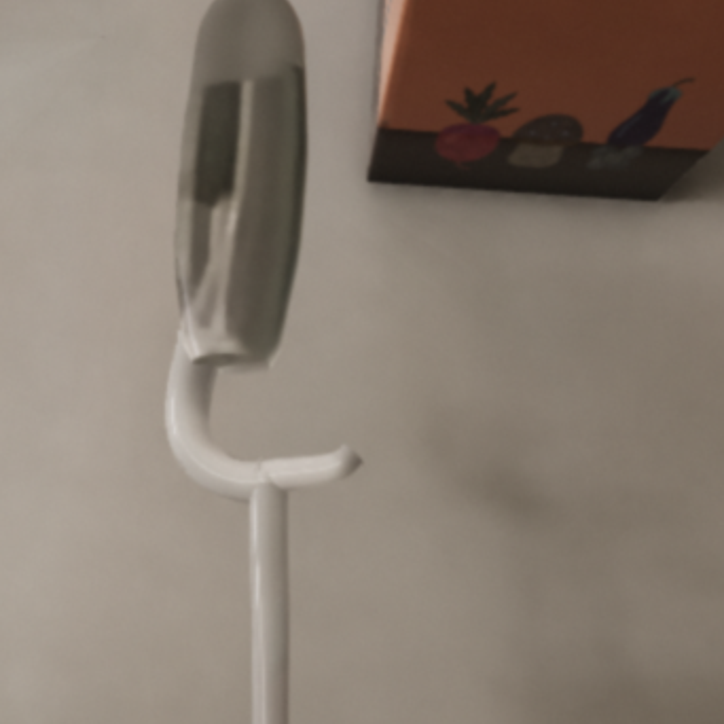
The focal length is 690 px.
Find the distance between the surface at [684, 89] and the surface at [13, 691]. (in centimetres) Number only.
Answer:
30.0
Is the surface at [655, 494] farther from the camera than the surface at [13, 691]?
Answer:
yes
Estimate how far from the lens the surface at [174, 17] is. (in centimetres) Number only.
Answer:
30.8
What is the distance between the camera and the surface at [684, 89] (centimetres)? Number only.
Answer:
24.2
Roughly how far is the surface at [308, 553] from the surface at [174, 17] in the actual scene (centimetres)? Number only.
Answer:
22.4
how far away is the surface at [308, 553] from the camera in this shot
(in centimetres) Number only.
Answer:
24.9
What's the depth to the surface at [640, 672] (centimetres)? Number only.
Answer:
25.0
